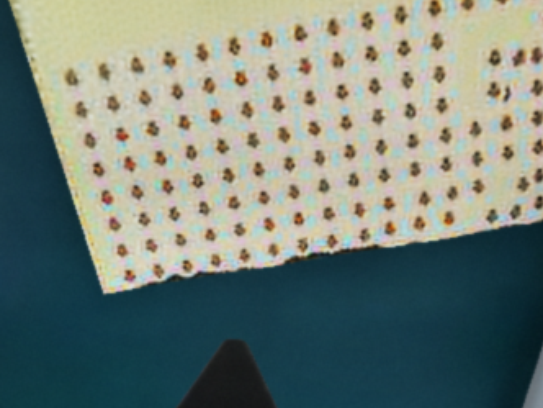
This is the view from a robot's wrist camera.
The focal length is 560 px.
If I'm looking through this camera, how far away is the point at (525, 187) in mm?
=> 151 millimetres
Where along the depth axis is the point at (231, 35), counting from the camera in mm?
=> 138 millimetres
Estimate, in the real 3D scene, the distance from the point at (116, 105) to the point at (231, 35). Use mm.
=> 33 millimetres
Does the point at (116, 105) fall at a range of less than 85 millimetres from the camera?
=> no
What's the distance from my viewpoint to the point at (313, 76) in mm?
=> 141 millimetres
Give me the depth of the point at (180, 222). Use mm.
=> 151 millimetres
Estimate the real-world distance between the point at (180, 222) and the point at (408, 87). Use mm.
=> 68 millimetres
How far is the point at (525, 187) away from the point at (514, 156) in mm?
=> 9 millimetres
